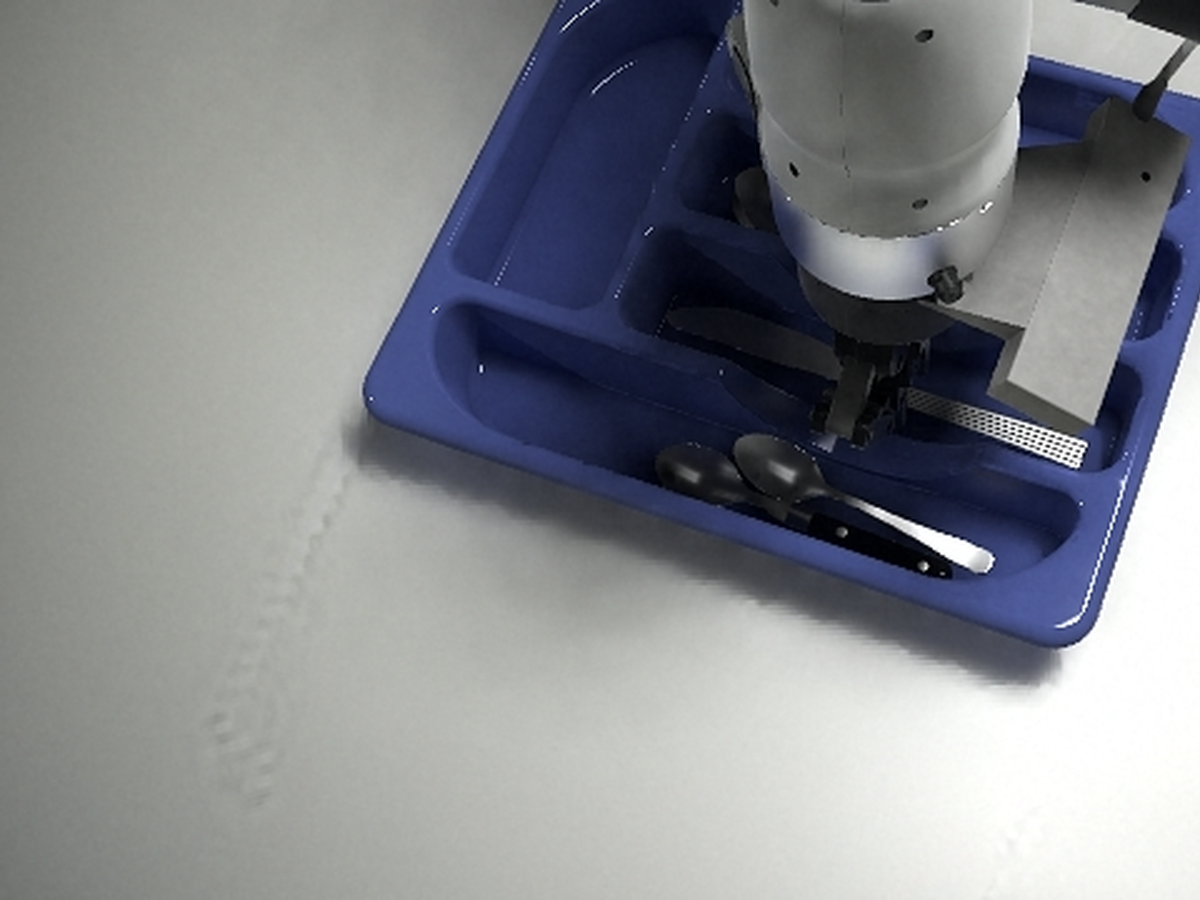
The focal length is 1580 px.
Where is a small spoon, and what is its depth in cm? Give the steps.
Pixel: (783, 458)
Edges: (735, 446), (987, 572)
Apparent size = √((987 − 735)² + (572 − 446)²) = 282 px
Real size ≈ 13.0 cm
Distance = focal length × real size / apparent size = 1580 × 13.0 / 282 = 72.8 cm
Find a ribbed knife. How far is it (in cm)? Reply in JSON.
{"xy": [753, 338], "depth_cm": 76.2}
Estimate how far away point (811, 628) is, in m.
0.712
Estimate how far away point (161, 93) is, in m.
0.844
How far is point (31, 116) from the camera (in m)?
0.843
